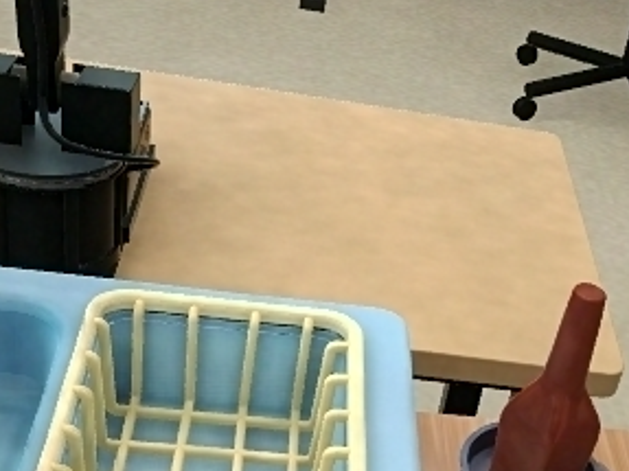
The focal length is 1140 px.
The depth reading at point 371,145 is 101.0 cm.
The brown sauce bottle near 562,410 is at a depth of 46.9 cm.
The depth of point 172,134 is 97.8 cm.
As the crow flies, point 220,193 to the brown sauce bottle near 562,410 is 48.0 cm.
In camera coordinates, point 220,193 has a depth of 90.4 cm.
